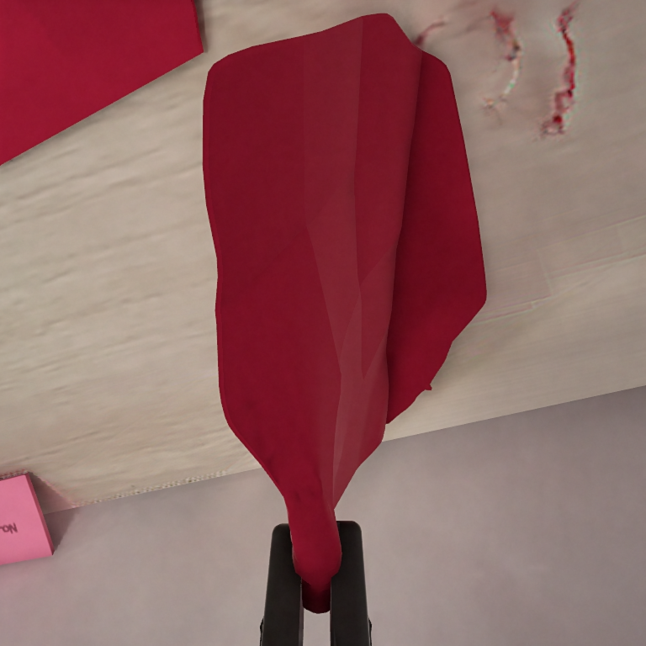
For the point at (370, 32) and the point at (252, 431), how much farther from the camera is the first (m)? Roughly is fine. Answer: Something like 0.04 m.
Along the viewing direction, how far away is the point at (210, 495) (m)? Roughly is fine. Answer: Approximately 0.31 m.
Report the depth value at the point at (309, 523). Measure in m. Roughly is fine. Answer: Maybe 0.10 m.
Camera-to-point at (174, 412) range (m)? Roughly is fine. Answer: It's 0.29 m away.
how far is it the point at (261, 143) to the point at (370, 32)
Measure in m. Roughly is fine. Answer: I'd say 0.07 m.
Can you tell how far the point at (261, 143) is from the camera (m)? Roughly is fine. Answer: I'd say 0.10 m.
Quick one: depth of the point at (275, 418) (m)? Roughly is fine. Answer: 0.10 m from the camera.
